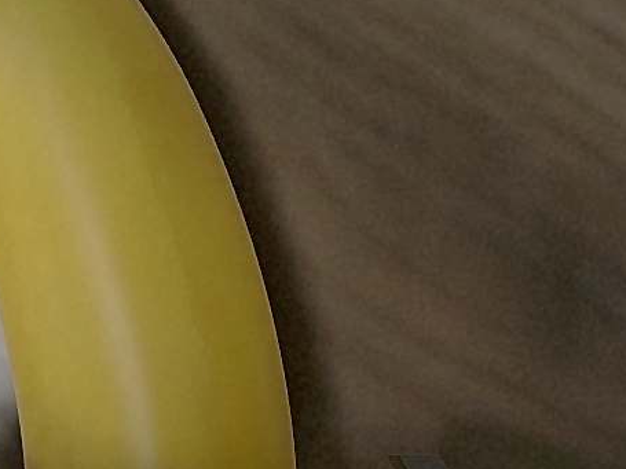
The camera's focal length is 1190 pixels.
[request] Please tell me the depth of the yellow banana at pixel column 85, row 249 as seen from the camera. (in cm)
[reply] Around 14 cm.
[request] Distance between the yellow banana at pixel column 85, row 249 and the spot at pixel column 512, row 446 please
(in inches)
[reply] Around 3 in.
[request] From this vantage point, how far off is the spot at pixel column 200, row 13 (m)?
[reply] Around 0.17 m.
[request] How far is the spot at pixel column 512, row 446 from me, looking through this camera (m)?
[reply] Around 0.18 m.
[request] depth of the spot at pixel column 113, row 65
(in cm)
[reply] Around 14 cm.
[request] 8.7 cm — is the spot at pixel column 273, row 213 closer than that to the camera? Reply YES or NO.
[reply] NO.
